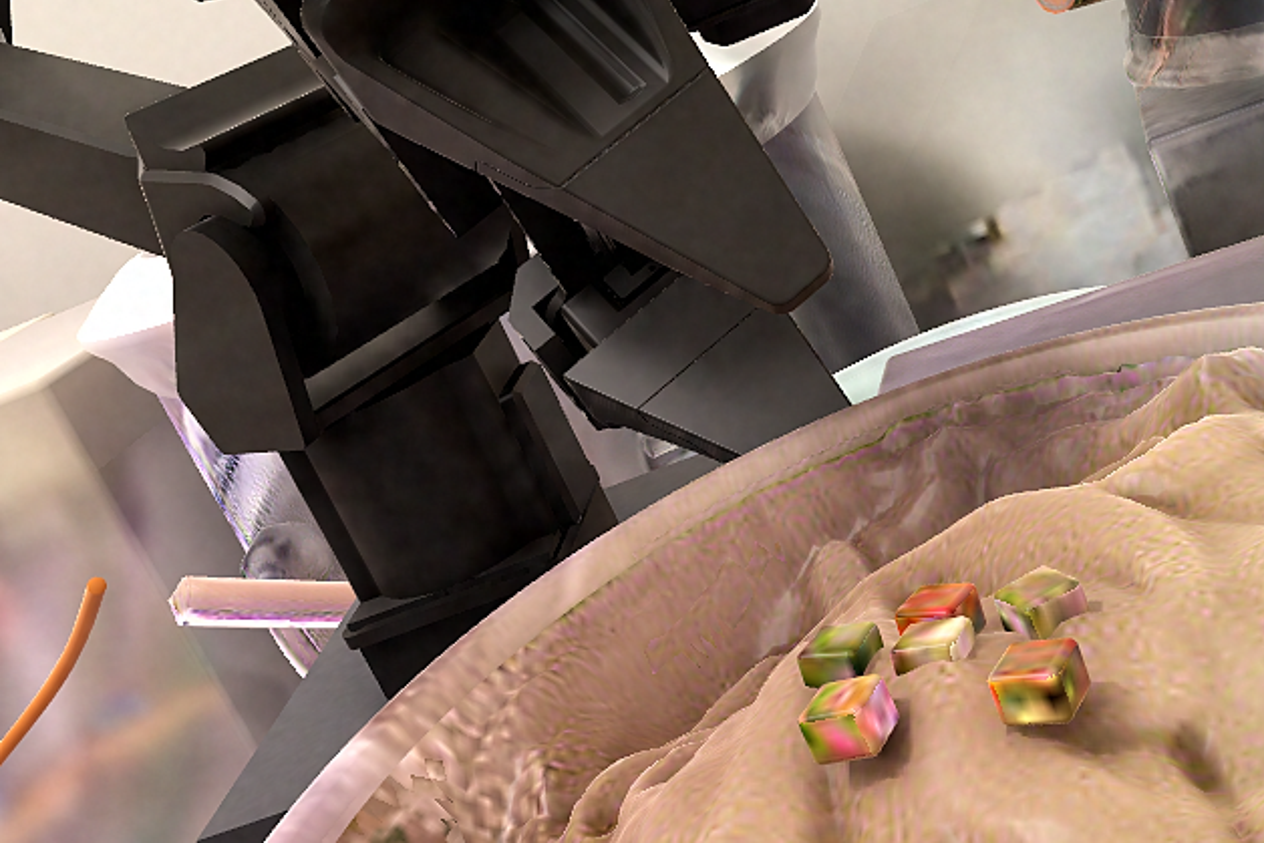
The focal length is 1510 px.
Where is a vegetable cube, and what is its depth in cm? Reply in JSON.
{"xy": [846, 650], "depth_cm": 17.2}
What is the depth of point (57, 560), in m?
1.418
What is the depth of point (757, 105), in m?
1.183
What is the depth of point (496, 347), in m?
0.415
